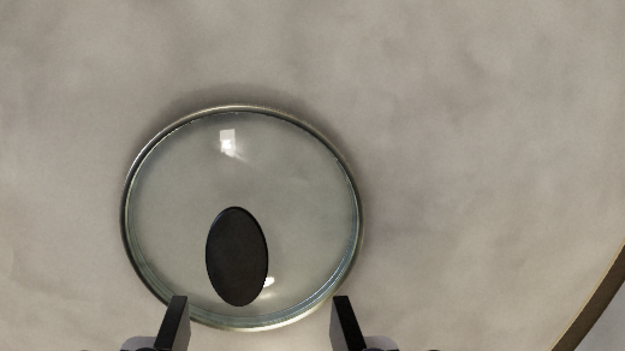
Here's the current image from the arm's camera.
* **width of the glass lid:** 6.5 inches.
